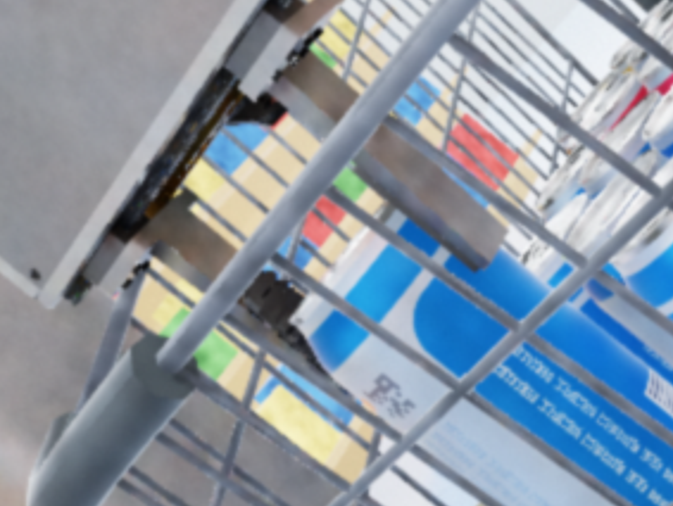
The range from the camera to point (x=441, y=176) is 379 mm.
Point (x=388, y=105) lies at roughly 286 mm from the camera.
Point (x=265, y=51) sits 351 mm from the camera.
Point (x=196, y=459) has a depth from the camera of 373 mm.
